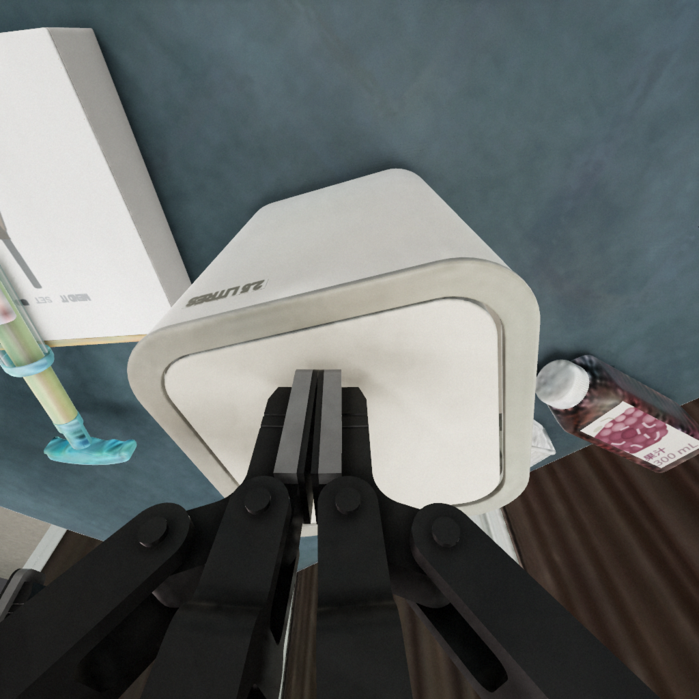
The dark purple juice bottle at [656, 429] is at a depth of 29.3 centimeters.
Pixel [165, 257] and the dark purple juice bottle at [656, 429] sit about 40.4 centimeters from each other.
Relative to the camera, pixel [103, 326] sits at a depth of 25.4 centimeters.
Between pixel [575, 41] and pixel [573, 437], the one closer to the camera is pixel [575, 41].
